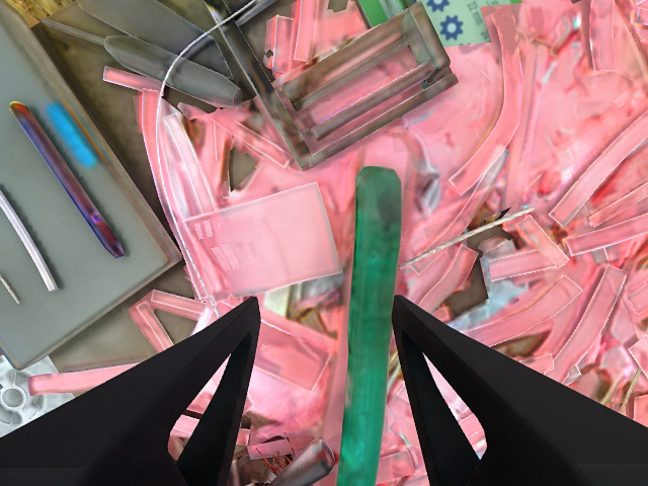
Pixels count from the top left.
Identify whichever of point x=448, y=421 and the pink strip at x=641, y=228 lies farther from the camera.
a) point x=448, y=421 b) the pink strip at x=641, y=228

b

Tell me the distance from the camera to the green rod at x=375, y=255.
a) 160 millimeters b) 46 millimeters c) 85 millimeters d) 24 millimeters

a

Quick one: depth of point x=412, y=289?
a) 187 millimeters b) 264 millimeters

a

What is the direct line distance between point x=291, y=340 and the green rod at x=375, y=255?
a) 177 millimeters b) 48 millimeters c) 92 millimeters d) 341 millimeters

c

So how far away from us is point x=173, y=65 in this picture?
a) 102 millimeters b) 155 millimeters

b

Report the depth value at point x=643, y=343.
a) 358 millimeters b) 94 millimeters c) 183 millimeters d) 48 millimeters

c

